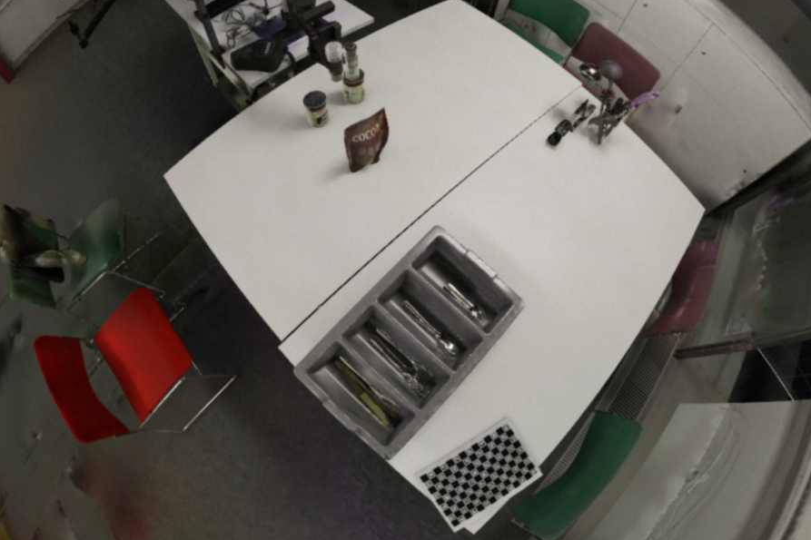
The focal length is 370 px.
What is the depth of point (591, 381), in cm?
99.0
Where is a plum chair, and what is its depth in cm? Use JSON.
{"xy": [688, 305], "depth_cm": 114.7}
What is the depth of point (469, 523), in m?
0.832
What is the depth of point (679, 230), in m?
1.191
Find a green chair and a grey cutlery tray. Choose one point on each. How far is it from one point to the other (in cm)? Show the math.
Green chair: pixel (88, 256), depth ≈ 112.0 cm
Grey cutlery tray: pixel (424, 258), depth ≈ 98.6 cm
Offset in the image plane ≈ 152.9 cm
Depth offset = 112.0 − 98.6 = 13.4 cm
Straight-line distance = √(offset in the image plane² + depth offset²) = √(152.9² + 13.4²) = 153.5 cm
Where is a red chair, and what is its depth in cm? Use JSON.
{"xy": [156, 367], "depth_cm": 107.5}
